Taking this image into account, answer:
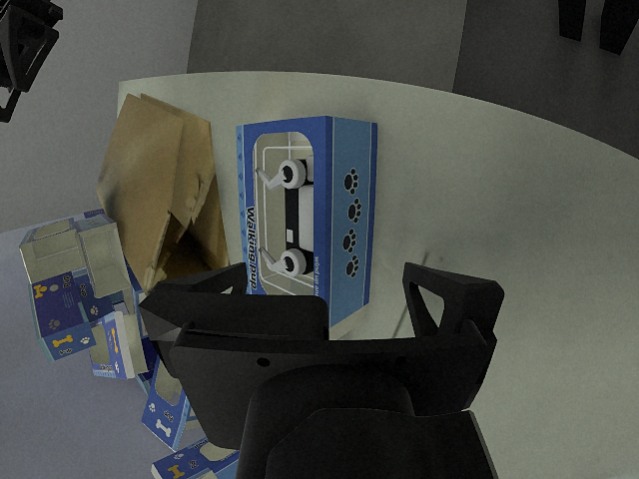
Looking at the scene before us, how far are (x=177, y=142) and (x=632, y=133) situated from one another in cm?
85.0

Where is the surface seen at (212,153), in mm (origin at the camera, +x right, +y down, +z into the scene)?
(-167, -134, 446)

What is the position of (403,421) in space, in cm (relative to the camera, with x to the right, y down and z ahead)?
(2.0, 4.2, 6.1)

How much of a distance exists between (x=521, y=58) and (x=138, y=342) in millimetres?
996

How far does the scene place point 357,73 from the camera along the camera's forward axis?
1.05 metres

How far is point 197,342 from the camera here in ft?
0.28

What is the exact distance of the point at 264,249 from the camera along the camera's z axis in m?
0.30

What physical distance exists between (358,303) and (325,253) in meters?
0.08

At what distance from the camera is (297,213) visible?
0.887 ft

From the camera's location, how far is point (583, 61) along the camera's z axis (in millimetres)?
394

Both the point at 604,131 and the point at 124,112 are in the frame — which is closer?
the point at 604,131

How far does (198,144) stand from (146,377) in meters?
0.47

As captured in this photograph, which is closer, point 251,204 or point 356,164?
point 356,164

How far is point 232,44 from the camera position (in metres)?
1.51

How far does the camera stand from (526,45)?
1.542 ft

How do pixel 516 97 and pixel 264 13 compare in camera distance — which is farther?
pixel 264 13

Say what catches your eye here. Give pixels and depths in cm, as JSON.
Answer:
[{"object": "leaning blue box", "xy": [64, 322], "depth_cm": 42.5}, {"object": "blue toy box", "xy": [350, 158], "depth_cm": 23.5}, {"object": "open ended box", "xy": [104, 244], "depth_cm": 55.8}]

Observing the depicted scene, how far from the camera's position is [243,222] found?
303mm
